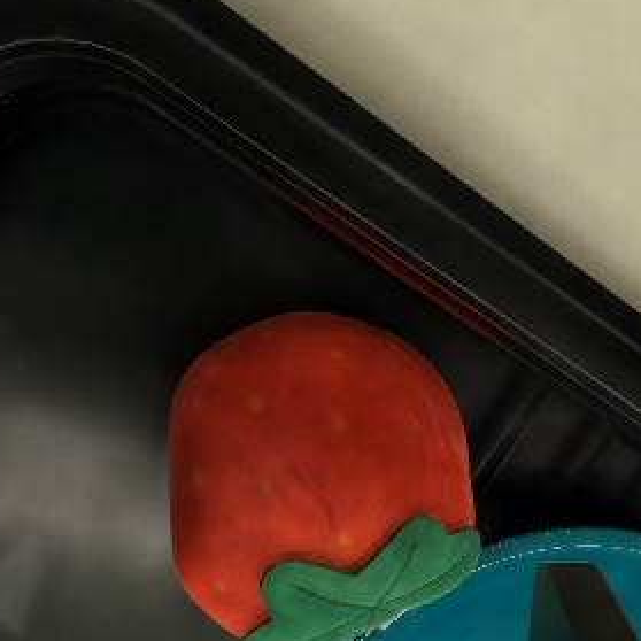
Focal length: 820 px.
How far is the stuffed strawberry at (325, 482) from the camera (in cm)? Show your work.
Physical size ≈ 4.5 cm
Edges: (170, 503), (468, 463)
Size in the image = sqrt((468 - 170)^2 + (503 - 463)^2) = 301 px
Distance = focal length * physical size / size in the image = 820 * 4.5 / 301 = 12.3 cm
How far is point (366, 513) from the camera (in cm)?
11.1
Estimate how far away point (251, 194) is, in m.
0.141
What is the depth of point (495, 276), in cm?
12.1
